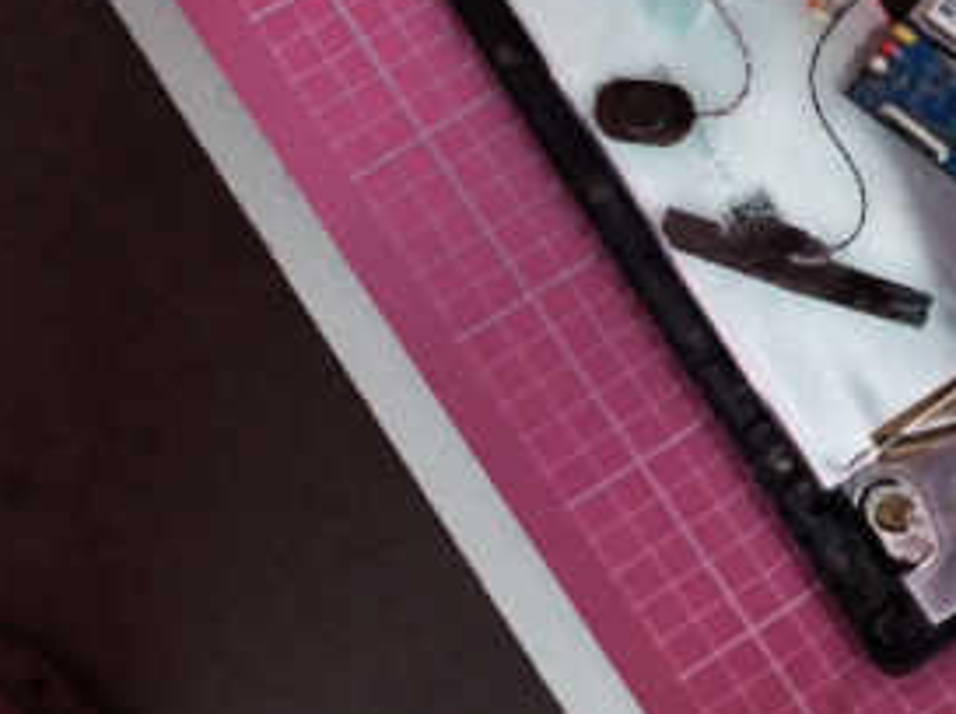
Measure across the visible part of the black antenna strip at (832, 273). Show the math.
Real span ≈ 7.0 cm
Edge pixels: (665, 212), (931, 309)
Apparent span = sqrt((931 - 665)^2 + (309 - 212)^2) = 283 px
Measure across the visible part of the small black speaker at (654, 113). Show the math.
Real span ≈ 2.5 cm
Edge pixels: (595, 107), (696, 118)
Apparent span = sqrt((696 - 595)^2 + (118 - 107)^2) = 102 px
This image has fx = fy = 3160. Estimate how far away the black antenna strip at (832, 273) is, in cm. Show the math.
Distance = focal length * real span / apparent span = 3160 * 7.0 / 283 = 78.2 cm
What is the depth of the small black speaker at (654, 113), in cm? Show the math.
Distance = focal length * real span / apparent span = 3160 * 2.5 / 102 = 77.5 cm
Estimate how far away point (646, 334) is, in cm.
78.9
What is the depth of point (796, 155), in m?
0.794
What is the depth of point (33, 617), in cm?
108.6
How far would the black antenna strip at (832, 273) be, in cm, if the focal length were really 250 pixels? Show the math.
Distance = focal length * real span / apparent span = 250 * 7.0 / 283 = 6.2 cm
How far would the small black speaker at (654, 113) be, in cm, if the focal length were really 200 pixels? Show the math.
Distance = focal length * real span / apparent span = 200 * 2.5 / 102 = 4.9 cm
